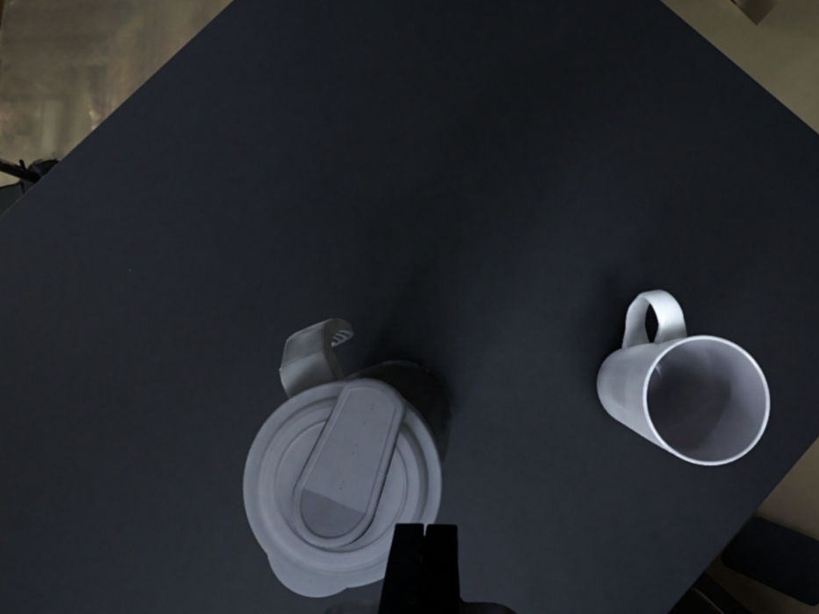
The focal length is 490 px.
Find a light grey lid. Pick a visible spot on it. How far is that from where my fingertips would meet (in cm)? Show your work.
Where the fingertips would meet: pixel (425, 564), depth ≈ 12.3 cm
Light grey lid: pixel (343, 496), depth ≈ 20.7 cm
Ahead = object depth − fingertip depth = 20.7 − 12.3 = 8.4 cm
Right of the fingertips ≈ -3.9 cm
Down from the fingertips ≈ 1.6 cm
Distance = √(ahead² + right² + down²) = √(8.4² + (-3.9)² + 1.6²) = 9.4 cm
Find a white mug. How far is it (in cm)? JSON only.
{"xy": [640, 387], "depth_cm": 32.9}
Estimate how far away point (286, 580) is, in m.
0.208
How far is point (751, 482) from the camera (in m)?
0.437
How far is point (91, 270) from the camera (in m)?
0.458
